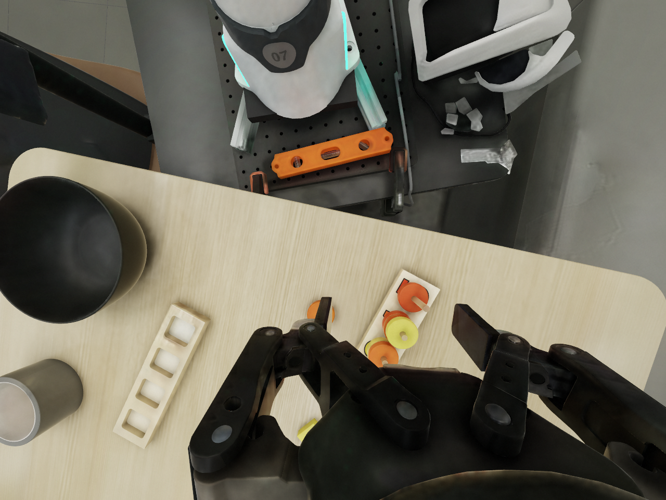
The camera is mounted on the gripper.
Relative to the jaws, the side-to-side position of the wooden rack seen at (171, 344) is 270 mm to the left.
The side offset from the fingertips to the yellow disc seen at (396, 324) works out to 28 mm to the right.
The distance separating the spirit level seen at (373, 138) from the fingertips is 294 mm.
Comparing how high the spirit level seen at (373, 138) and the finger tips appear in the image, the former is higher.
